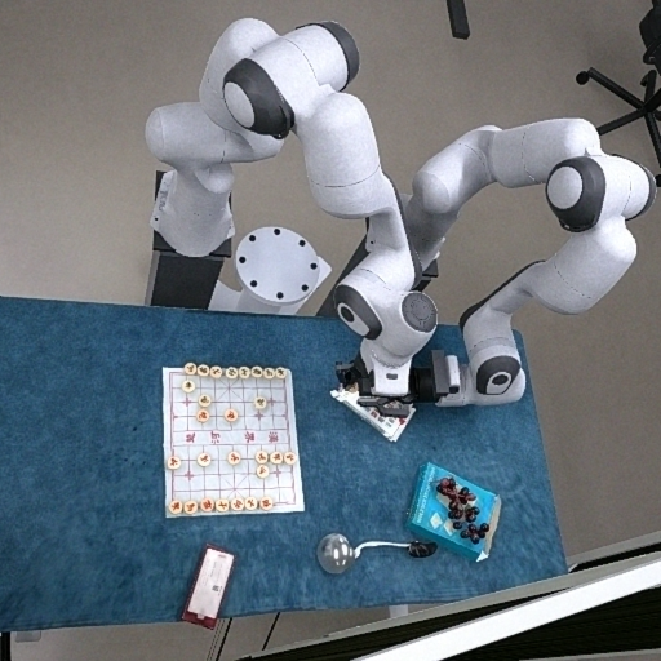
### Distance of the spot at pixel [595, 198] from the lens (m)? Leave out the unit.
1.2

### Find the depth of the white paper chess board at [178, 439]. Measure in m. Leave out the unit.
1.5

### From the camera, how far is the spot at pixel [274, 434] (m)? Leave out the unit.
1.5

